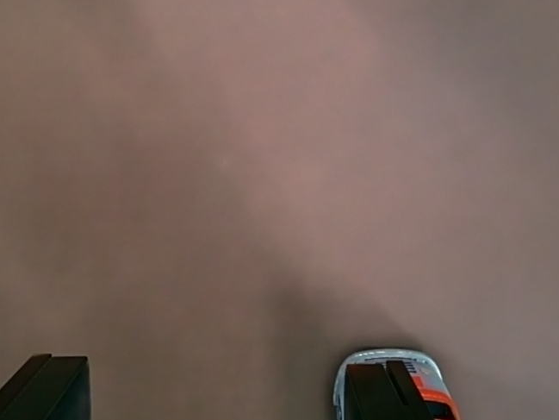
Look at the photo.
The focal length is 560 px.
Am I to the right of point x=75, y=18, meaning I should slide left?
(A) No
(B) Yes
(B) Yes
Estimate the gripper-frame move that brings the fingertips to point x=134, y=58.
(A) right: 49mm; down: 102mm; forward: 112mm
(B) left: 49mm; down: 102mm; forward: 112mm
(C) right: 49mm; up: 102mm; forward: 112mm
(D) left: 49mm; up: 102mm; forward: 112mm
(D) left: 49mm; up: 102mm; forward: 112mm
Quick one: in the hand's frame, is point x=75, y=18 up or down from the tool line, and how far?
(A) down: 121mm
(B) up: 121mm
(B) up: 121mm
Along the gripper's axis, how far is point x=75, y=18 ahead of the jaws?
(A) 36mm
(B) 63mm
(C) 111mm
(C) 111mm
